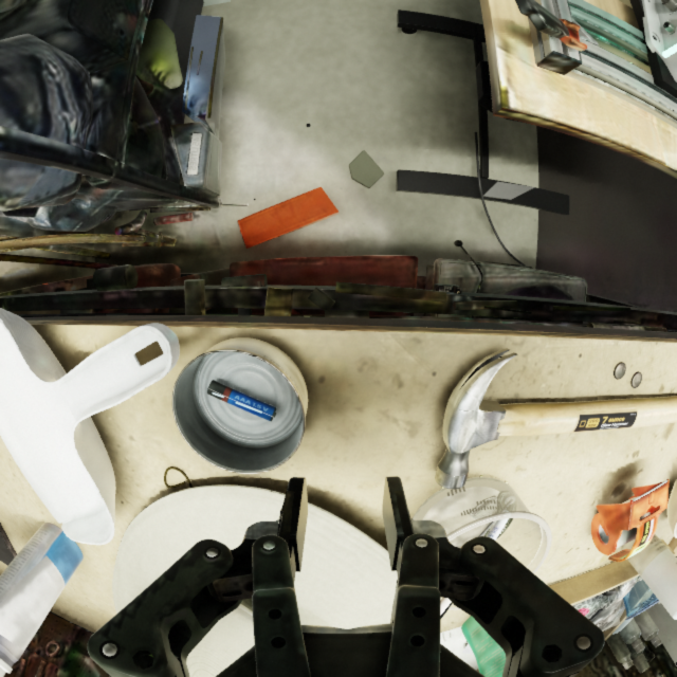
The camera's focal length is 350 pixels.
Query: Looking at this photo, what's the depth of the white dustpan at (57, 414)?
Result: 9.4 inches
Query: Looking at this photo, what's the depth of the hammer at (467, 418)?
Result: 8.3 inches
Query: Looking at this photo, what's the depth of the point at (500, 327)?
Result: 10.0 inches
